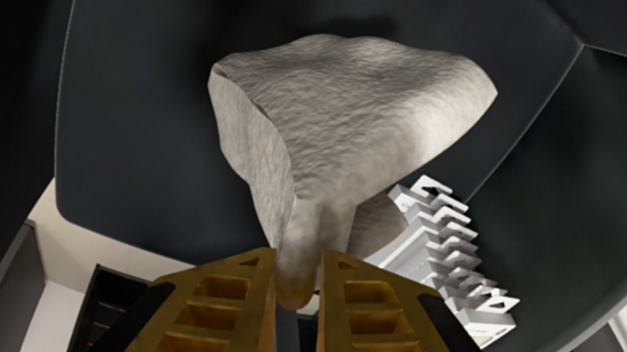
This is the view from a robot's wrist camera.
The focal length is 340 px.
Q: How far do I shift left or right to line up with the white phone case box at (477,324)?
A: 0.139 m to the right, roughly.
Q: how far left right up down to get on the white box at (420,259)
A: Move 0.107 m to the right and 0.152 m down.
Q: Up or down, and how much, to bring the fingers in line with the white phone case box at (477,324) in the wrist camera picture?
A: I'd say 0.152 m down.
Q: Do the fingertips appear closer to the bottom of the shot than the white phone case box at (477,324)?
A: No.
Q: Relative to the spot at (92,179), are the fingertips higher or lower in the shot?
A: The fingertips are lower in the shot.
